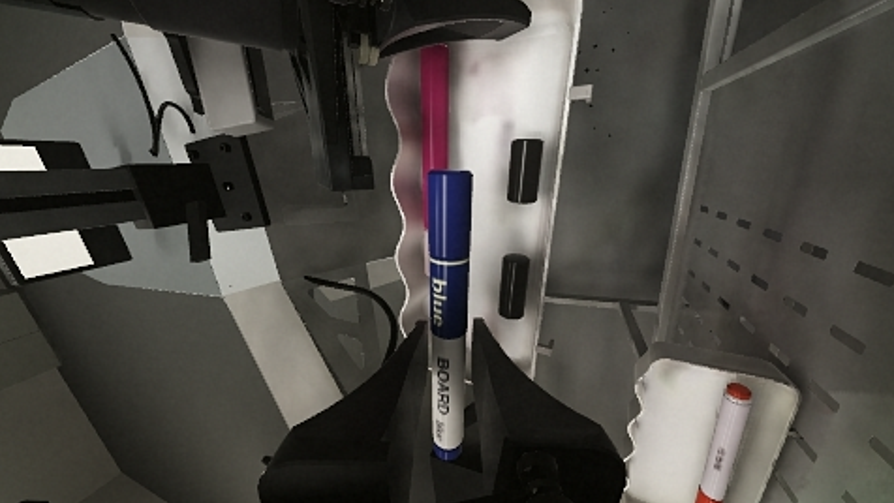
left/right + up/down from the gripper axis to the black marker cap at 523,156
3.5 centimeters right, 7.5 centimeters up

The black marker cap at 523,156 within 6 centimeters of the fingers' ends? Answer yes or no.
no

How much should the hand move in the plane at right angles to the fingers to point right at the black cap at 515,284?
3.6 centimeters right, 0.8 centimeters up

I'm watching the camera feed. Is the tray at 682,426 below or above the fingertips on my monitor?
below

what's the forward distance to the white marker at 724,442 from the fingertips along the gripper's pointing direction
5.9 centimeters

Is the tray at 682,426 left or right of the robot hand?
right

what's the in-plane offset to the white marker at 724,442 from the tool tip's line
21.6 centimeters right, 13.7 centimeters down

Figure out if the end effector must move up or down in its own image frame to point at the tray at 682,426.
down

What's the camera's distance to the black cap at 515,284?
15.6 centimeters

